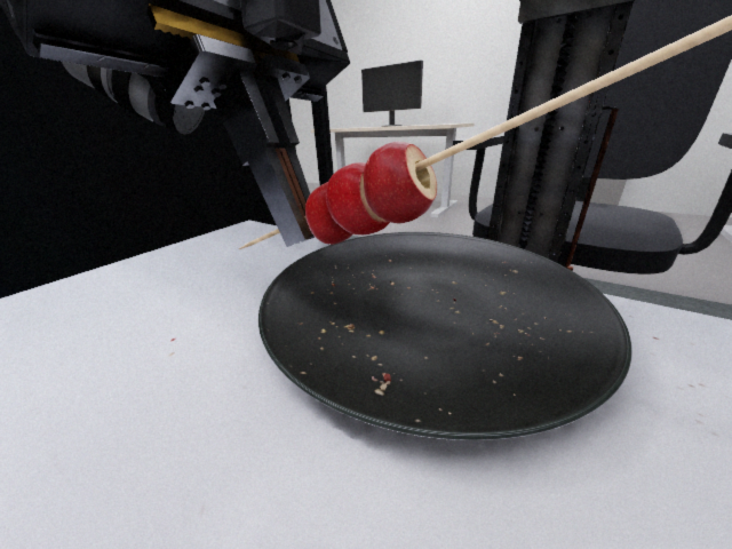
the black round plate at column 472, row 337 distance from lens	0.165 m.
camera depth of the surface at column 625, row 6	0.404 m.
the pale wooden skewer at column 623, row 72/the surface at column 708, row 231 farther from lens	The surface at column 708, row 231.
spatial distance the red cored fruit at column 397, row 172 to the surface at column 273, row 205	0.076 m.
